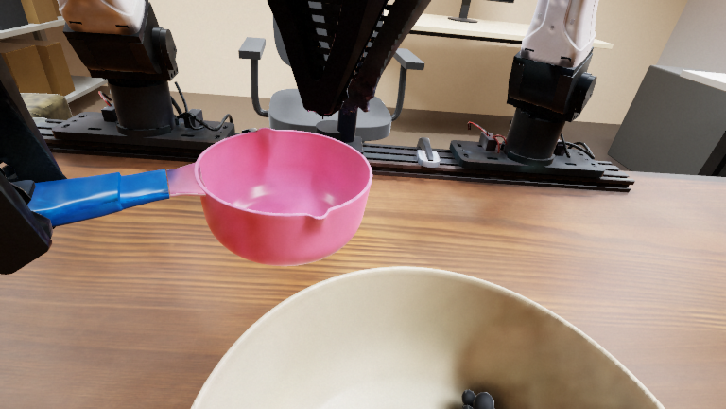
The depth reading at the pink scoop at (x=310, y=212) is 18.8 cm.
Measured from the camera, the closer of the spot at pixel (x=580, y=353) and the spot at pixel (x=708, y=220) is the spot at pixel (x=580, y=353).
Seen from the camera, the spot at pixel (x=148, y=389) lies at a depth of 22.9 cm.
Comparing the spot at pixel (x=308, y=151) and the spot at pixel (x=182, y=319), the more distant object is the spot at pixel (x=182, y=319).
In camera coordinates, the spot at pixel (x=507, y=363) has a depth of 18.6 cm.
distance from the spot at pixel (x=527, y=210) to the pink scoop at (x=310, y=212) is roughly 34.9 cm
